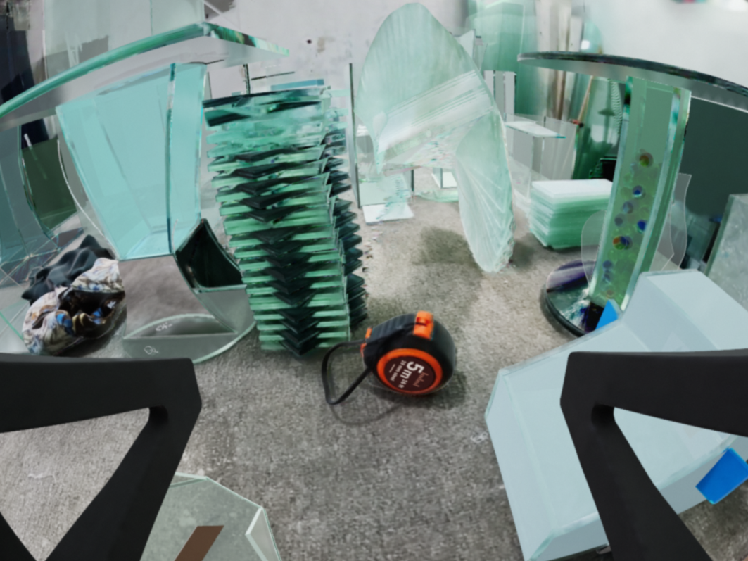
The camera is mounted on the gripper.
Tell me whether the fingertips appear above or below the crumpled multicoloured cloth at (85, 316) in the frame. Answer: In the frame, the fingertips are below the crumpled multicoloured cloth at (85, 316).
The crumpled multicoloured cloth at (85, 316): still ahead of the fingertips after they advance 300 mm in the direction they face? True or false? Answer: false
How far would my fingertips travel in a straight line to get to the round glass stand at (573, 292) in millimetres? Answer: Approximately 378 mm.
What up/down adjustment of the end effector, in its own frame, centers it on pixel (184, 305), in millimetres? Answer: The TCP, moving up or down in the end effector's frame to center on pixel (184, 305), needs to go 60 mm down.
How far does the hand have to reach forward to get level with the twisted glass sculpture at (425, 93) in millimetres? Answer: 275 mm in the pointing direction.
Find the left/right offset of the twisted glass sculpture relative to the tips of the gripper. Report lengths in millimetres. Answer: 31 mm to the right.
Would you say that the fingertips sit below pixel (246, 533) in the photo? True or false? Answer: False.
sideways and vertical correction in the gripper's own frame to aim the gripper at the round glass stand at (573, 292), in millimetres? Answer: Move 212 mm to the right and 60 mm down.
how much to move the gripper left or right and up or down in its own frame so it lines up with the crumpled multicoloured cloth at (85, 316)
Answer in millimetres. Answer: The sideways and vertical offset from the gripper's axis to the crumpled multicoloured cloth at (85, 316) is 372 mm to the left and 75 mm down.
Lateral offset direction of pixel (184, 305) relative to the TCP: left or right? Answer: Easy: left.
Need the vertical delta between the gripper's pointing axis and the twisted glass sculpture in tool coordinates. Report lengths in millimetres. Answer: Move 147 mm up.
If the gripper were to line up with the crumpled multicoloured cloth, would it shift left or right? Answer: Hmm, left.
